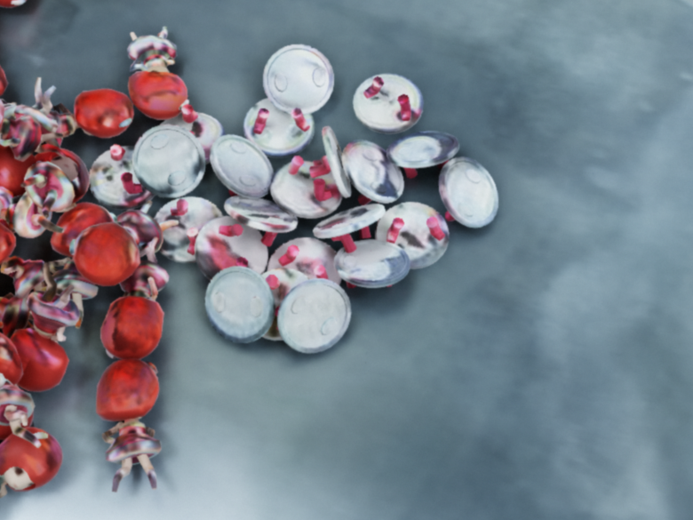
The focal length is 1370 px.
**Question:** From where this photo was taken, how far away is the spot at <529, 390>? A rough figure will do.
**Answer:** About 18 inches.

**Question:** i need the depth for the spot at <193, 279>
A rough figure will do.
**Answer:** Roughly 18 inches.

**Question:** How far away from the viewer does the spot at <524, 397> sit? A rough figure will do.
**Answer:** About 18 inches from the camera.

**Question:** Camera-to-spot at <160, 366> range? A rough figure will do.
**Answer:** It's about 18 inches away.

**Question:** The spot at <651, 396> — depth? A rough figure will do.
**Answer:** Maybe 18 inches.

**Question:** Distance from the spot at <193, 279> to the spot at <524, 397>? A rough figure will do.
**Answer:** I'd say 5 inches.

